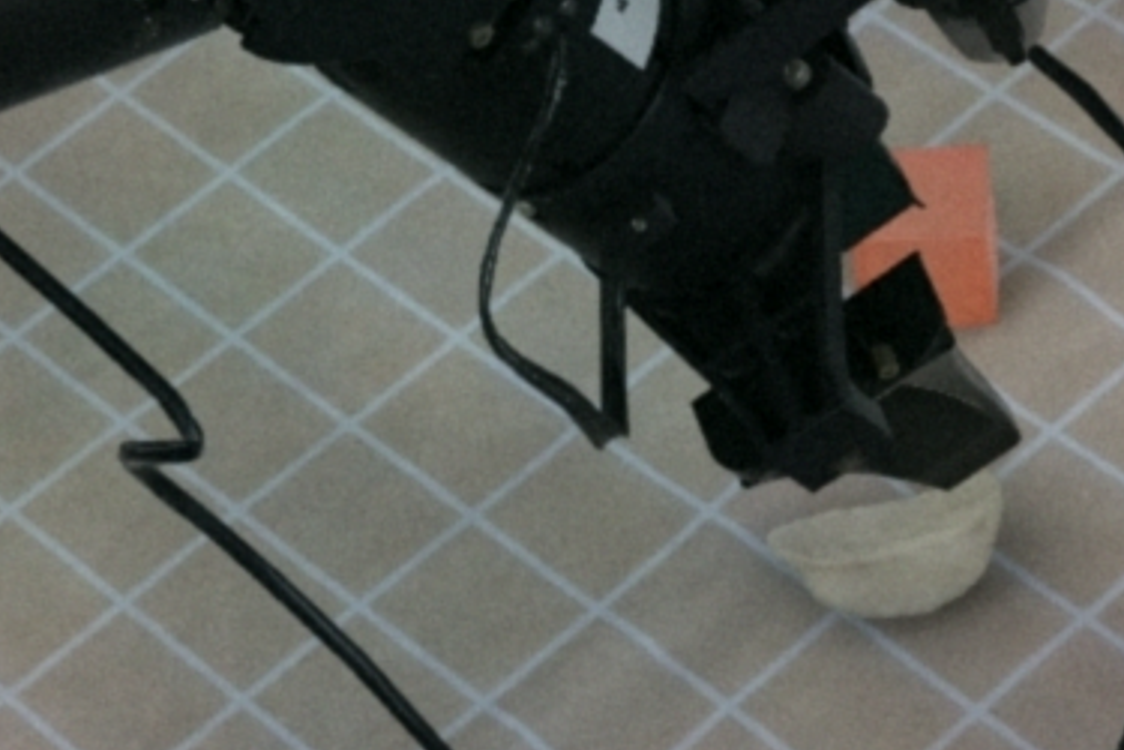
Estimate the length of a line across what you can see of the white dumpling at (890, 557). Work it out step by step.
Physical size ≈ 5.0 cm
Opposite edges: (800, 581), (997, 530)
Size in the image = √((997 - 800)² + (581 - 530)²) = 203 px
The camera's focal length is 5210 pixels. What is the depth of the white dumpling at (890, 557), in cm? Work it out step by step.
Distance = focal length × physical size / size in the image = 5210 × 5.0 / 203 = 128.3 cm
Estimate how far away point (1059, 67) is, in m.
0.962
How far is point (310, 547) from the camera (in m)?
1.336
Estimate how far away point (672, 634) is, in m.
1.299
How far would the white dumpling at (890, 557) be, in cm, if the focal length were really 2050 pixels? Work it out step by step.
Distance = focal length × physical size / size in the image = 2050 × 5.0 / 203 = 50.5 cm
